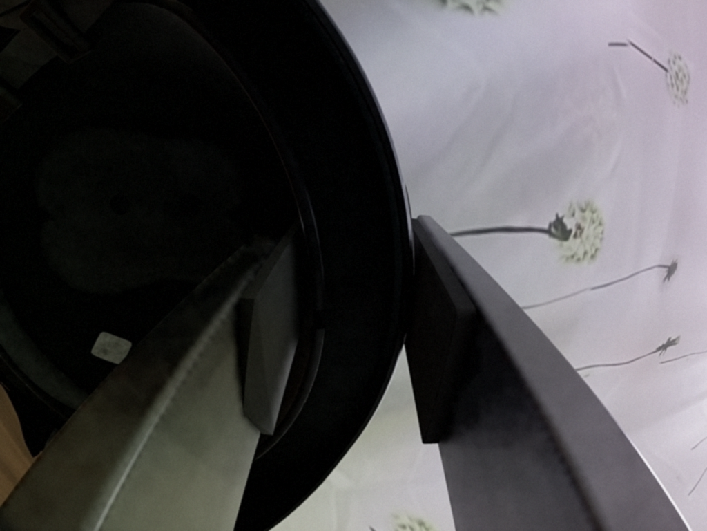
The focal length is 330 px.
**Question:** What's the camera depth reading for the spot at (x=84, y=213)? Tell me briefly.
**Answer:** About 15.3 cm.

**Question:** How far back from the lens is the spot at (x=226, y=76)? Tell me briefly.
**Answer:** 10.6 cm, roughly.

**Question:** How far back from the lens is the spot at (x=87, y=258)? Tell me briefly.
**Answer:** Roughly 15.9 cm from the viewpoint.

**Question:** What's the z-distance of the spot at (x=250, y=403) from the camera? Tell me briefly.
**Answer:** It's about 4.5 cm away.

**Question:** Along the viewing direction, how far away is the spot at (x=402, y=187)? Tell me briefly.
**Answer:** The camera is 6.3 cm from the spot at (x=402, y=187).

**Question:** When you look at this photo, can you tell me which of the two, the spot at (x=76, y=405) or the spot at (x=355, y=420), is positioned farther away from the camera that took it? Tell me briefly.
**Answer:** My answer is the spot at (x=76, y=405).

